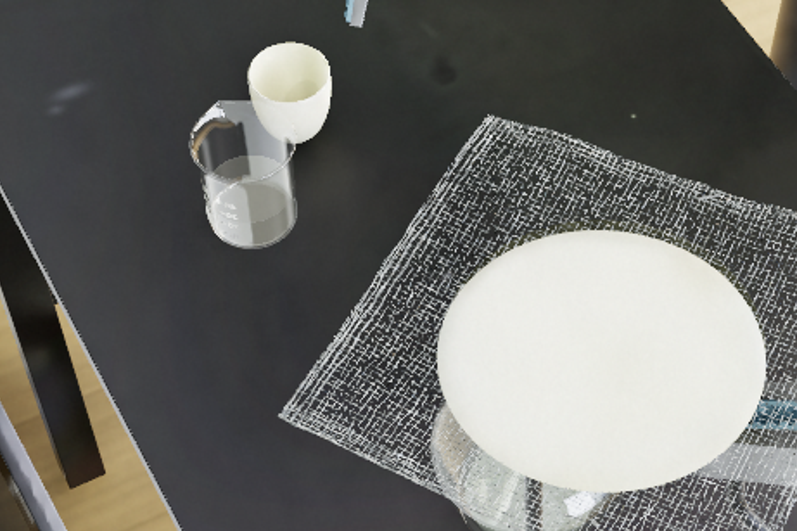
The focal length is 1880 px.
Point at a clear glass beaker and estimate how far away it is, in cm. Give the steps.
Location: (225, 146)
Edge pixels: (243, 100), (243, 249)
Apparent span = 249 - 100 = 149 px
Physical span ≈ 7.5 cm
Depth = focal length × physical span / apparent span = 1880 × 7.5 / 149 = 94.6 cm
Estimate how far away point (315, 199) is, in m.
0.973
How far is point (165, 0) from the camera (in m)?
1.045
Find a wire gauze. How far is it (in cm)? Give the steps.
Location: (666, 332)
Edge pixels: (437, 353), (765, 368)
Apparent span = √((765 - 437)² + (368 - 353)²) = 328 px
Physical span ≈ 10.2 cm
Depth = focal length × physical span / apparent span = 1880 × 10.2 / 328 = 58.5 cm
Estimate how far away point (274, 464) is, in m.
0.890
